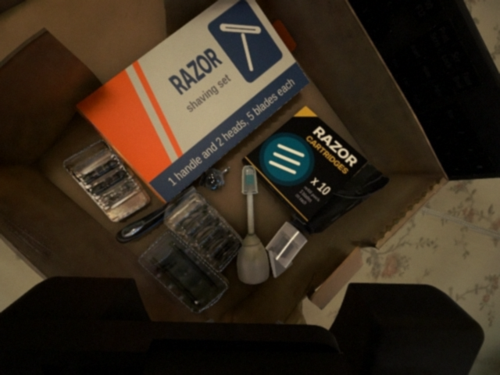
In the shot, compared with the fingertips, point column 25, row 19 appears higher.
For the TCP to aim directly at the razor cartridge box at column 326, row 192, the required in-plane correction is 8 cm right and 5 cm up.
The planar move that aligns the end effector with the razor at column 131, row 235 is 11 cm left and 2 cm up.
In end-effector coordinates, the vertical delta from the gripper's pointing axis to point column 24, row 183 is 7 cm up.
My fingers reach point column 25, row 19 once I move 20 cm left, 21 cm up and 13 cm forward.
